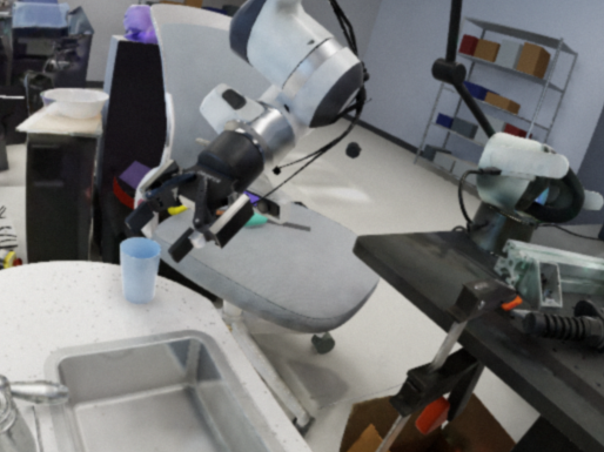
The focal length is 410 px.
measured distance the headset at (514, 176) to the blue cup at (142, 289) ... 0.444 metres
less depth (the blue cup at (142, 289) vs the white bowl at (81, 105)) ... the blue cup
which farther the headset at (514, 176) or the spot at (281, 338) ... the spot at (281, 338)
nearest pick (the spot at (208, 417), the spot at (516, 398)) ... the spot at (208, 417)
